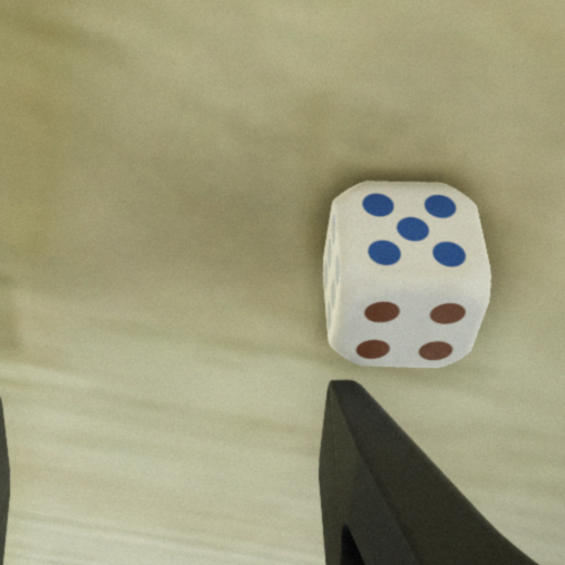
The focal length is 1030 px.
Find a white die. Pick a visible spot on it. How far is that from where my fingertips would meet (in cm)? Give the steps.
Where the fingertips would meet: pixel (163, 430), depth ≈ 11.4 cm
White die: pixel (398, 255), depth ≈ 9.5 cm
Ahead = object depth − fingertip depth = 9.5 − 11.4 = -1.9 cm
Right of the fingertips ≈ 2.2 cm
Down from the fingertips ≈ -2.0 cm
Total distance = √(ahead² + right² + down²) = √((-1.9)² + 2.2² + (-2.0)²) = 3.5 cm
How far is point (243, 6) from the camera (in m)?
0.087
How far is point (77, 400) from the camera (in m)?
0.135
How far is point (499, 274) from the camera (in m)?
0.113
